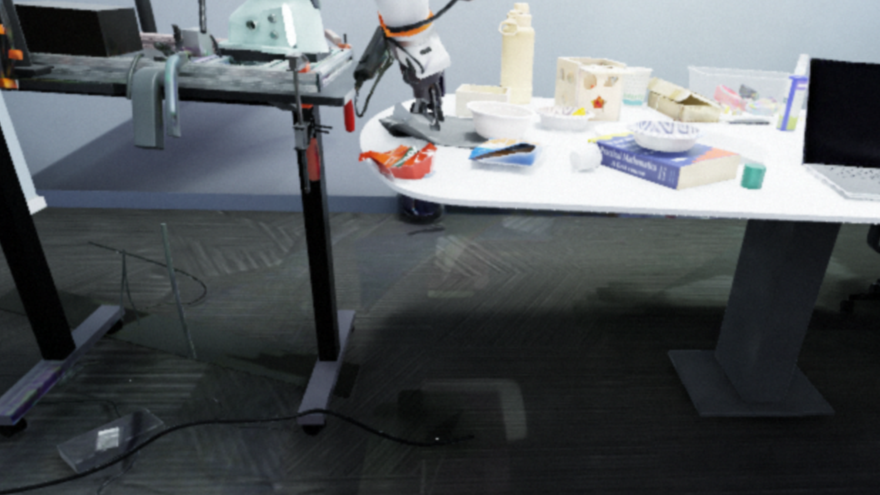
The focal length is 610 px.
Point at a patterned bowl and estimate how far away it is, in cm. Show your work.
Location: (575, 121)
Edge pixels: (540, 118), (588, 118)
Span in pixels = 588 − 540 = 48 px
True span ≈ 11.8 cm
Distance from the camera = focal length × true span ÷ span in pixels = 610 × 11.8 ÷ 48 = 150.0 cm
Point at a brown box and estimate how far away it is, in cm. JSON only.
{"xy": [687, 103], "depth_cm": 190.1}
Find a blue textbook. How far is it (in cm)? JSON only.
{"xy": [701, 165], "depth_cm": 110.0}
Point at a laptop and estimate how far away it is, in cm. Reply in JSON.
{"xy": [853, 141], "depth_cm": 129.8}
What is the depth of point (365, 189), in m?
3.04
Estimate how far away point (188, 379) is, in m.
1.75
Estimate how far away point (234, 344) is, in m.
1.92
